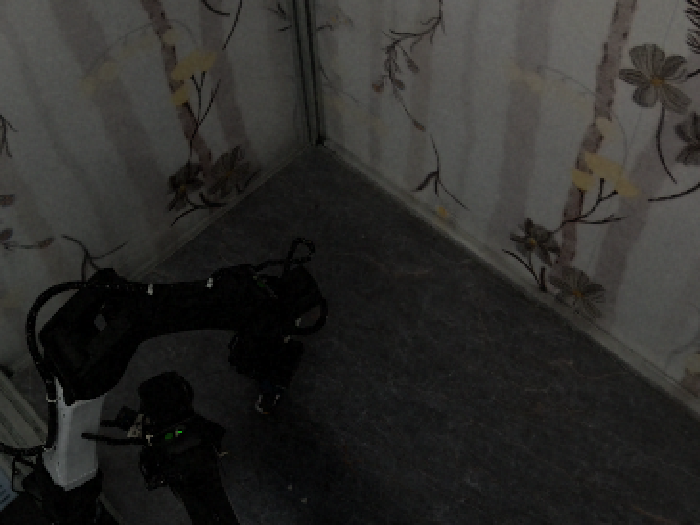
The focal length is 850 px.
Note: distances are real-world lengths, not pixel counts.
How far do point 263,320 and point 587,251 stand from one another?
535 mm

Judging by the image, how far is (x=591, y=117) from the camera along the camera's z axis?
3.797 ft

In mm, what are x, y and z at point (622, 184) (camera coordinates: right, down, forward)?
(380, -111, 1202)

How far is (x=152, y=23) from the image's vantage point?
1.233m

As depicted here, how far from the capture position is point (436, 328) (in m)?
1.427

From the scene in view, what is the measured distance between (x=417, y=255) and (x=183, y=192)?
0.437m

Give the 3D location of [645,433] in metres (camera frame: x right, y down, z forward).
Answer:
(0.441, 0.254, 1.318)

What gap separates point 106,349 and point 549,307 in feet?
2.616

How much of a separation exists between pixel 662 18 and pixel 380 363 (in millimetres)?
688

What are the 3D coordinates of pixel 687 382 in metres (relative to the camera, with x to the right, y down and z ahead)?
(0.524, 0.183, 1.366)

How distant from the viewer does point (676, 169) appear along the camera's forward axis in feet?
3.647

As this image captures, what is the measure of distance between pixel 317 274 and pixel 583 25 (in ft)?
2.111

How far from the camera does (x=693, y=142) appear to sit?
1.061m

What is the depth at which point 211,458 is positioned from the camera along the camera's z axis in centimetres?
100.3

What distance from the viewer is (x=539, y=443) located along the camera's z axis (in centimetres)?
131.4

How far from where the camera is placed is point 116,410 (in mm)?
1366

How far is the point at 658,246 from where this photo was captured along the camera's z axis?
123.0 centimetres
